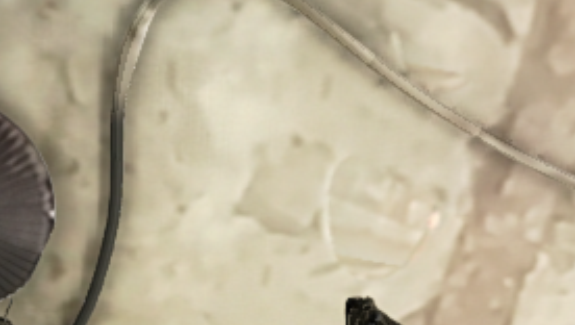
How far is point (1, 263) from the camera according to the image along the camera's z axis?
0.942 feet

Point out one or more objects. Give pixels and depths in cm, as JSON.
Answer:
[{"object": "power cord", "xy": [455, 117], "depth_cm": 30.5}]

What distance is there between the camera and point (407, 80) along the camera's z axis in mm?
299

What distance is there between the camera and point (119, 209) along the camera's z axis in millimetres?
298

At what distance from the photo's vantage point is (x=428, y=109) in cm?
30.4
